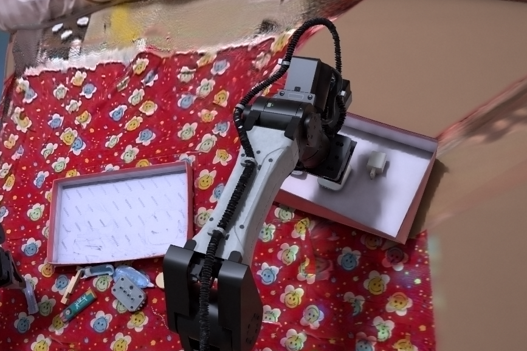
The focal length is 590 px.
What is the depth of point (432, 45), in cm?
110.4
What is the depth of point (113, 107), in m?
1.271
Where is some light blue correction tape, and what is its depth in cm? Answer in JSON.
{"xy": [138, 278], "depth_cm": 108.6}
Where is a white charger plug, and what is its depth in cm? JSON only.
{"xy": [372, 167], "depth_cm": 99.4}
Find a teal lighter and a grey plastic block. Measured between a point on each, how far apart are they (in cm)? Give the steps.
Teal lighter: pixel (85, 300), depth ≈ 110.7 cm
Grey plastic block: pixel (127, 298), depth ≈ 107.4 cm
Difference across the image ≈ 8.4 cm
Depth difference = 110.7 - 107.4 = 3.3 cm
Straight-line distance = sqrt(difference across the image^2 + depth difference^2) = sqrt(8.4^2 + 3.3^2) = 9.0 cm
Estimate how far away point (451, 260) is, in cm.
94.6
